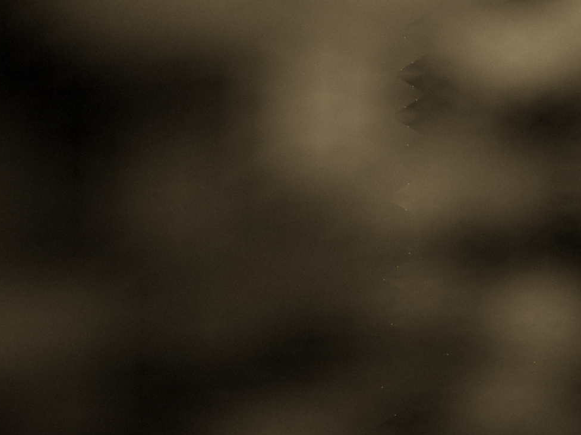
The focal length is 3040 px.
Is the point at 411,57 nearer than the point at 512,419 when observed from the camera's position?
Yes

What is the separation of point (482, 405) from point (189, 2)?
526 millimetres

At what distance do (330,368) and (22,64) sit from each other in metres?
0.441

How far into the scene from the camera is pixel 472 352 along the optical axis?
2.897 meters

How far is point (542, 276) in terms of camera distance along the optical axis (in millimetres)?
2875

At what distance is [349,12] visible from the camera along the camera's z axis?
8.883ft

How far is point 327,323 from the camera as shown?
9.349 feet

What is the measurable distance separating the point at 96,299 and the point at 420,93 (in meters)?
0.352

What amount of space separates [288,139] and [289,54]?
0.084 m

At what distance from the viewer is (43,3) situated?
8.668 ft

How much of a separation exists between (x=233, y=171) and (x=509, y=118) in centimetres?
25.9

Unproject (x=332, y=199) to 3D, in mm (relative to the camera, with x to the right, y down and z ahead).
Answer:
(38, -16, 2790)

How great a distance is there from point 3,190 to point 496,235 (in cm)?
47.0

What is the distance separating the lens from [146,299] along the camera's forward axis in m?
2.798

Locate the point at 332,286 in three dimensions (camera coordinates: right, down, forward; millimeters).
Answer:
(40, 64, 2832)

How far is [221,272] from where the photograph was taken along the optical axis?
2.801 metres

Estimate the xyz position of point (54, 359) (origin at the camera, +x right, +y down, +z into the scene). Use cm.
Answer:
(-21.8, 13.2, 280.6)

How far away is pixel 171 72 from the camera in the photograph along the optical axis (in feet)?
8.852

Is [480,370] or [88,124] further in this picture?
[480,370]

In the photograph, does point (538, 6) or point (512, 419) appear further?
point (512, 419)

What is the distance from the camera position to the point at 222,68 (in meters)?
2.707
